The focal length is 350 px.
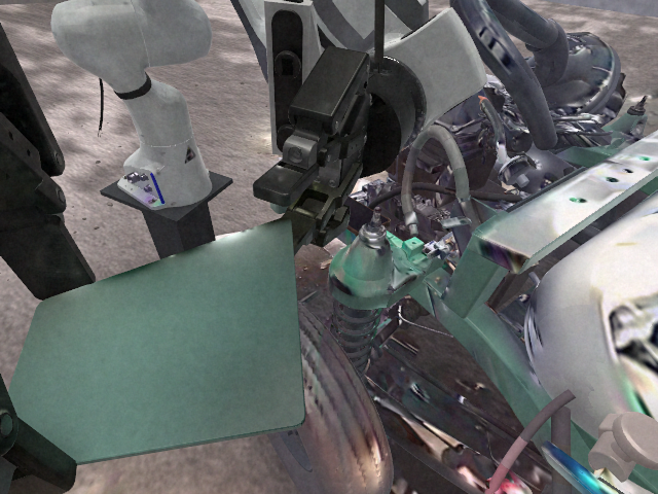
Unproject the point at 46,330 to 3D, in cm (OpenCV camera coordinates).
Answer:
(-10.8, 3.2, 13.6)

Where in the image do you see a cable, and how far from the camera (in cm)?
(536, 422), 38.4 cm

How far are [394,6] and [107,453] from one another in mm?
368

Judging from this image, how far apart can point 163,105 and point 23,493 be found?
2.346 feet

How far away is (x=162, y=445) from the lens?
0.11 metres

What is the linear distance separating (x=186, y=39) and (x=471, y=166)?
0.60 metres

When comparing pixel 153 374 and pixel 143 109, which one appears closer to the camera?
pixel 153 374

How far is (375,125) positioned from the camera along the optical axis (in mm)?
266

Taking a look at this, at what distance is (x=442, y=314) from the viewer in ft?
1.74

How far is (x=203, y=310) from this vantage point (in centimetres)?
14.9

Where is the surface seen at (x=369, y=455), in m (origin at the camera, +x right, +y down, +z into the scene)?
(0.056, 0.287, 0.488)

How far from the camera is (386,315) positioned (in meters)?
1.07

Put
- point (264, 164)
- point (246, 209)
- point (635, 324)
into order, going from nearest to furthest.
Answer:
1. point (635, 324)
2. point (246, 209)
3. point (264, 164)

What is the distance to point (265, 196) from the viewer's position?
179 mm

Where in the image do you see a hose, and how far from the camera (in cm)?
(455,166), 42.6 cm

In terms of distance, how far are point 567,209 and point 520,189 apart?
0.56 m

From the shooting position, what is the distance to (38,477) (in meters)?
0.09

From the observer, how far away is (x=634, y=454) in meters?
0.29

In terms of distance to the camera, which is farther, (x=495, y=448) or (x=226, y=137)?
(x=226, y=137)
